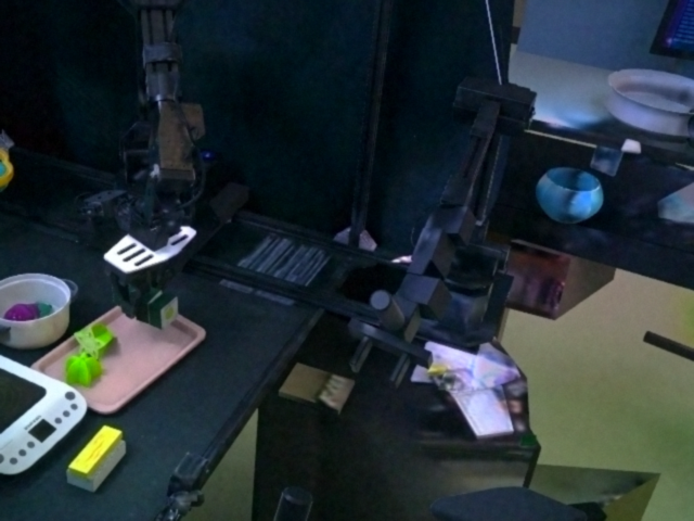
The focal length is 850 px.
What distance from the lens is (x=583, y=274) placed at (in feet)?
5.806

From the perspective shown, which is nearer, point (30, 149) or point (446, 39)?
point (446, 39)

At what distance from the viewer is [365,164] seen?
1.390 metres

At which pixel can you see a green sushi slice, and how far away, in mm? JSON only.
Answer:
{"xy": [155, 292], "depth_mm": 1192}

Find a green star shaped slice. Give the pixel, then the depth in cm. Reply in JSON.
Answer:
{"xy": [84, 371], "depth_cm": 113.1}

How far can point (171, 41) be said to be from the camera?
1133mm

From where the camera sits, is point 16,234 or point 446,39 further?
point 16,234

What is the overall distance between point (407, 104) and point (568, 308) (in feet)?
2.206

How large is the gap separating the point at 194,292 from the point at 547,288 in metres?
0.761

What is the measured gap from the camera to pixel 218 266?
138.3 centimetres

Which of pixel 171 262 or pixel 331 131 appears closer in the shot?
pixel 171 262

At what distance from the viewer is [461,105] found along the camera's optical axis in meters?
1.105

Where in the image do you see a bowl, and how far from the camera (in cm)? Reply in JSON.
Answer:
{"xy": [669, 107], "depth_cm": 164.7}

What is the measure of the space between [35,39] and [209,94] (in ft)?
1.074

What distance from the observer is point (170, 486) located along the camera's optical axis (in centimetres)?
97.8

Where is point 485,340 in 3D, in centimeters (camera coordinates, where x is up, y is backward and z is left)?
(-12.0, -128.1, -20.9)

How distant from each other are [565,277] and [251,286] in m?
0.684

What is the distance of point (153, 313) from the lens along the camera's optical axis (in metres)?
1.172

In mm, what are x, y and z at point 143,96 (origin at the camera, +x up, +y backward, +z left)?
(254, -1313, 315)

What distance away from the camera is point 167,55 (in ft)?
3.656
